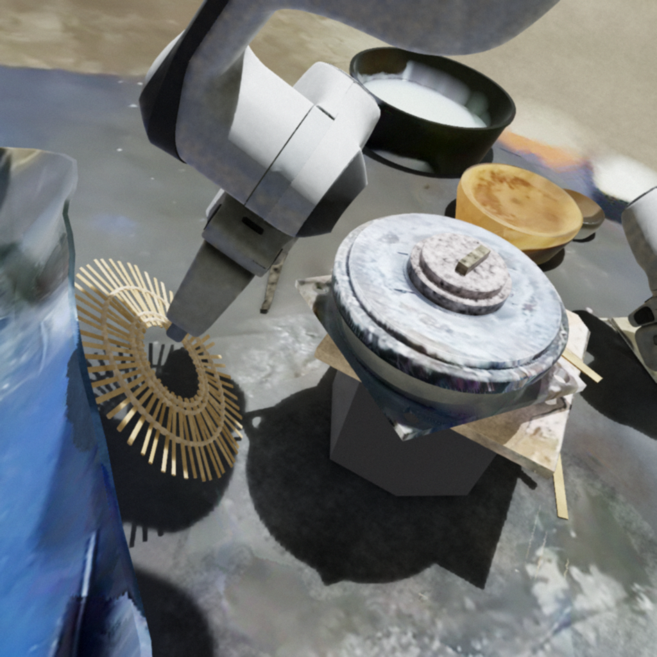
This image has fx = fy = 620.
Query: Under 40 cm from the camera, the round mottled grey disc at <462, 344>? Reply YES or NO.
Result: NO.
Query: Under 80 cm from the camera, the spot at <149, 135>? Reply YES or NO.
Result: YES.
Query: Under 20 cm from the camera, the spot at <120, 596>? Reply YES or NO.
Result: NO.
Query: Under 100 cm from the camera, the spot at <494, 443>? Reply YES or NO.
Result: YES.
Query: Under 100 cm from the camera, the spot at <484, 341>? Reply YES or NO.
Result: YES.
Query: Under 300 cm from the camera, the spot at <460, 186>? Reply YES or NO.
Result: YES.
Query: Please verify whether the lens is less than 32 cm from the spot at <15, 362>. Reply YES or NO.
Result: NO.
